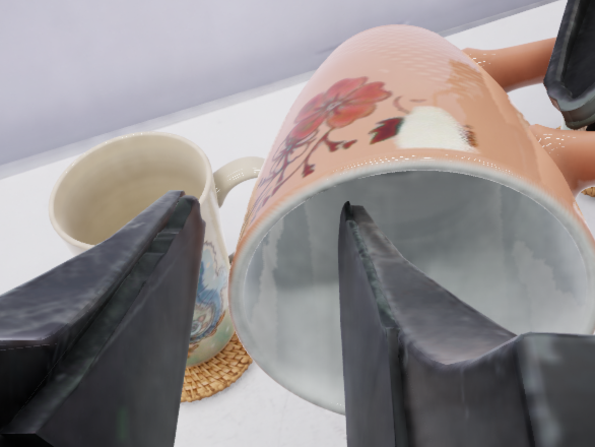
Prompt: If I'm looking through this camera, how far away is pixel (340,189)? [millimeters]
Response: 229

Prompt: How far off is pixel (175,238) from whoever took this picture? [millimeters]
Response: 125

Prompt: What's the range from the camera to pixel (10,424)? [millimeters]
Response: 66

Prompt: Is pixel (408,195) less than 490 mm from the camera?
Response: Yes

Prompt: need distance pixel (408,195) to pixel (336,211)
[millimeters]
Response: 28

